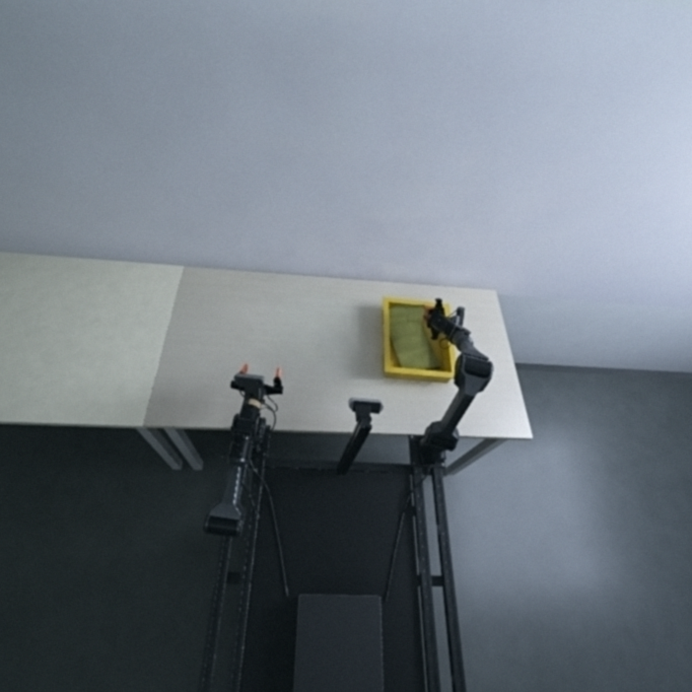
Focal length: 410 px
What's the z-distance of the spot at (x=40, y=570) from the camera, in feet? Digits only. 5.9
Any idea how far the spot at (x=177, y=531) is from the spot at (x=501, y=209), in feet? Digits only. 6.4
What distance is there between the spot at (x=36, y=265) and the spot at (x=660, y=162), in feet? Digits only. 7.6
Camera distance of the spot at (x=279, y=678), in feet? Digits only. 3.7
